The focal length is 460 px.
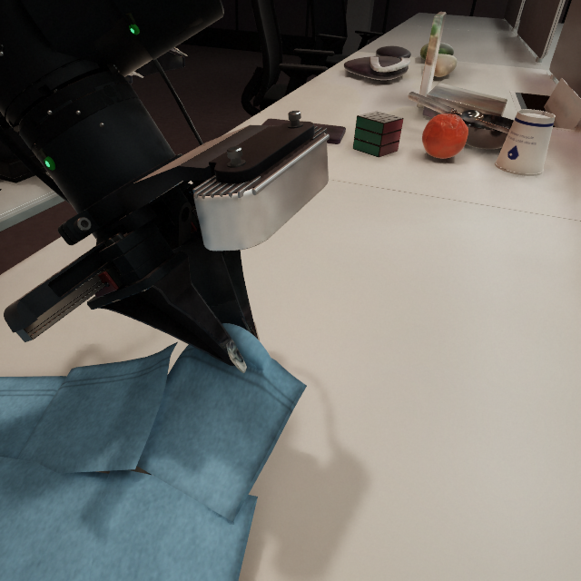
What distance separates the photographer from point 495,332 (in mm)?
414

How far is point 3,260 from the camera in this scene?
1.860 m

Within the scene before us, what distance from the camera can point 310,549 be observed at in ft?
0.824

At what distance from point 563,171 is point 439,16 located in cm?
46.4

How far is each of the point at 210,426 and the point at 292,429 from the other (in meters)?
0.073

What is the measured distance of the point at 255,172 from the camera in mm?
166

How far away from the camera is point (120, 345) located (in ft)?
1.236

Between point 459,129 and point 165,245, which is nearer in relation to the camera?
point 165,245

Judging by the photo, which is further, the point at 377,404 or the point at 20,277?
the point at 20,277

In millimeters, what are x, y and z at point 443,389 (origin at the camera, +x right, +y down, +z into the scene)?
(116, 76, 353)

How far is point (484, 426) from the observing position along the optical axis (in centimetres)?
32.6

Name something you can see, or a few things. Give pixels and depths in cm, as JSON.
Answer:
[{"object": "red orange fruit", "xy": [452, 129], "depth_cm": 75.2}, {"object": "paper cup", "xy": [531, 153], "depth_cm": 73.6}, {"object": "puzzle cube", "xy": [373, 142], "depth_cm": 78.6}, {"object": "thin upright slab", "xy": [433, 51], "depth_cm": 103.3}]

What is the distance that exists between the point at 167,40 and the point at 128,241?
0.096m

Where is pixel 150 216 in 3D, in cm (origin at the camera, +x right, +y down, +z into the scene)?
(-6.3, -3.3, 21.0)

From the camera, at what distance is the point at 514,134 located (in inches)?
29.22

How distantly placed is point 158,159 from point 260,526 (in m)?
0.204

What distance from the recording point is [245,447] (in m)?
0.253

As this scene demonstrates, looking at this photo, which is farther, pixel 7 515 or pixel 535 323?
pixel 535 323
